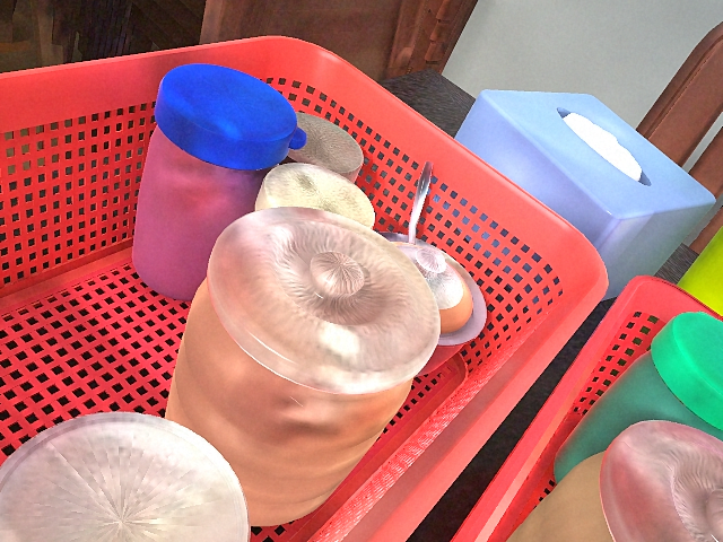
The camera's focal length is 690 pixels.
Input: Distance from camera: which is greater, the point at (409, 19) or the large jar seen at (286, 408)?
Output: Of the point at (409, 19) and the large jar seen at (286, 408), the one sitting further away is the point at (409, 19).
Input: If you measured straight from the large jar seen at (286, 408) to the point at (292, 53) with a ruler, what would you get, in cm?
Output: The large jar seen at (286, 408) and the point at (292, 53) are 23.5 centimetres apart.
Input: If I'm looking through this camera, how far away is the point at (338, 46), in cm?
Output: The depth of the point at (338, 46) is 114.2 centimetres.
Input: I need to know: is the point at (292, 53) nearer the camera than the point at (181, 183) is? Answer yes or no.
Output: No.
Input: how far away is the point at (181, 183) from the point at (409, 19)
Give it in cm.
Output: The 3D distance between the point at (409, 19) and the point at (181, 183) comes to 105.1 centimetres.
